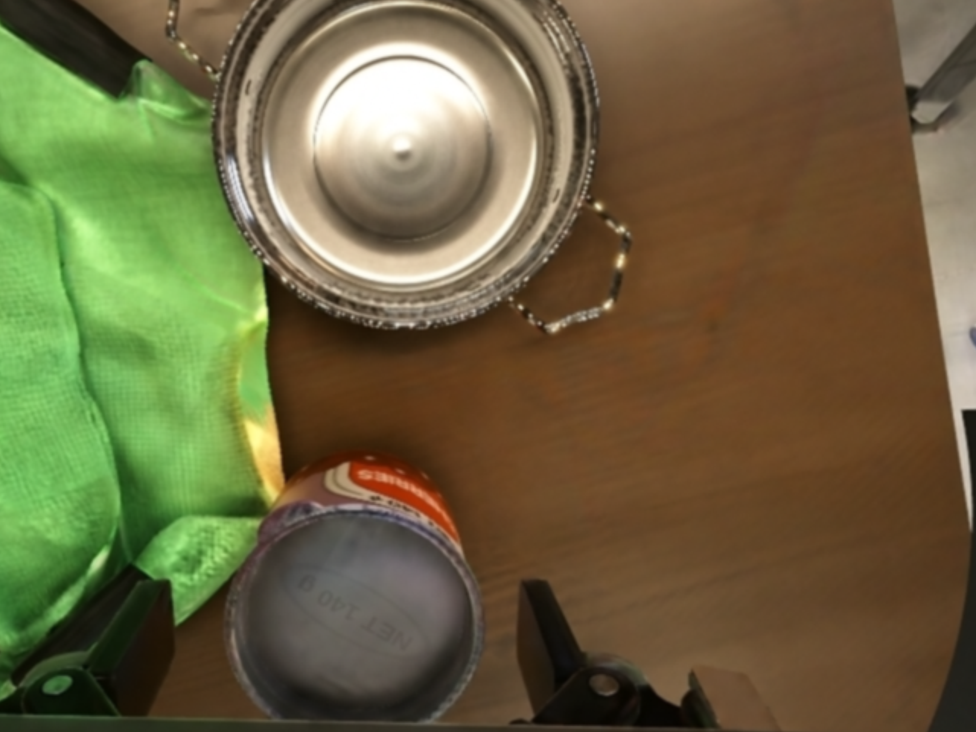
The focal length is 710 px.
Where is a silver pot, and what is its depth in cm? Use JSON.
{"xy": [393, 131], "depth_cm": 21.0}
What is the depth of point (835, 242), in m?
0.217
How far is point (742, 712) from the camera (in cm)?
11.6
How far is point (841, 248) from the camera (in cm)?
21.8
